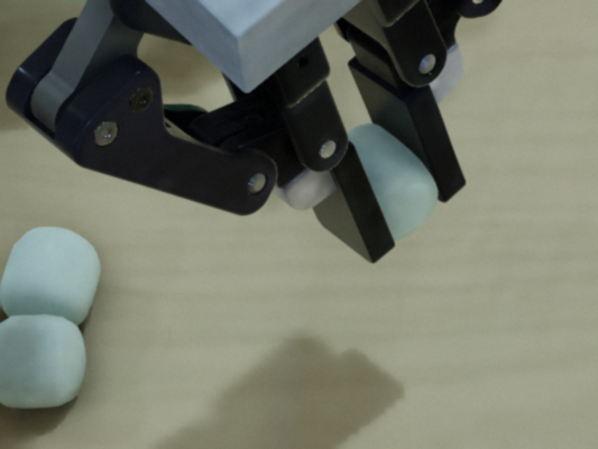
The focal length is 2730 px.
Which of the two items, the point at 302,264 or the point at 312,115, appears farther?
the point at 302,264

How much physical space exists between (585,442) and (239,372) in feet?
0.31

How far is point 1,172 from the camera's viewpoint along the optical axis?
0.76m

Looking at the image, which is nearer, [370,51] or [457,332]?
[370,51]

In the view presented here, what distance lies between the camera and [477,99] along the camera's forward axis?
2.359 feet

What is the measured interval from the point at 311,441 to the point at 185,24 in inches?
9.29

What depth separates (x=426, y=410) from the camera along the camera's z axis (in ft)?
2.17

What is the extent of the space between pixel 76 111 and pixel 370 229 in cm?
9.7

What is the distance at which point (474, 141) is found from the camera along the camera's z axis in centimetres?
71.0

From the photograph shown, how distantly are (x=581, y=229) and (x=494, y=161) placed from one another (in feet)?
0.12

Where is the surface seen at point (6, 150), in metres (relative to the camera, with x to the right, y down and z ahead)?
(-0.082, -0.021, 0.761)

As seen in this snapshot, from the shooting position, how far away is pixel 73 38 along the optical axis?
0.55 metres

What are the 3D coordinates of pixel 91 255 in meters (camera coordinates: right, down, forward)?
(-0.054, 0.008, 0.707)

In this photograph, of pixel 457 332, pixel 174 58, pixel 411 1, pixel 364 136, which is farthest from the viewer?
pixel 174 58

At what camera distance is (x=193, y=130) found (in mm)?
591

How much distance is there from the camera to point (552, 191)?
0.69 meters

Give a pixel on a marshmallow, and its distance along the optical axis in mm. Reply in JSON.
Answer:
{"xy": [42, 358], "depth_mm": 682}

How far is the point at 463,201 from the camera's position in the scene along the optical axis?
698 mm
